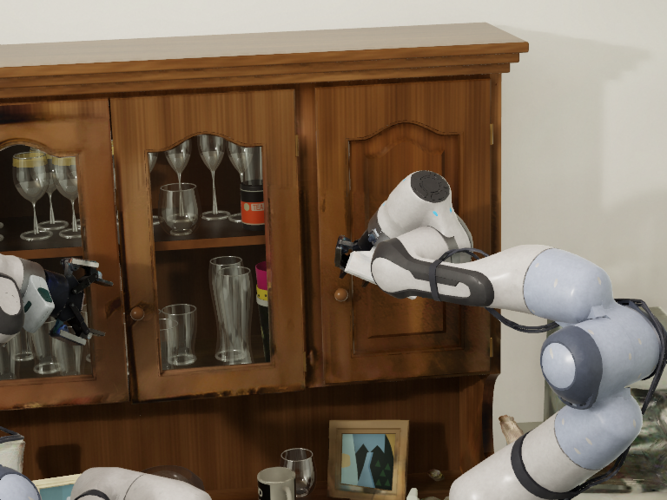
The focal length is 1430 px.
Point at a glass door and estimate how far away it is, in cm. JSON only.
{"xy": [219, 208], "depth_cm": 267.4}
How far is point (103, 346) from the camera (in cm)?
270.0
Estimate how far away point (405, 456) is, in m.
3.034
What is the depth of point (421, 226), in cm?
240.2
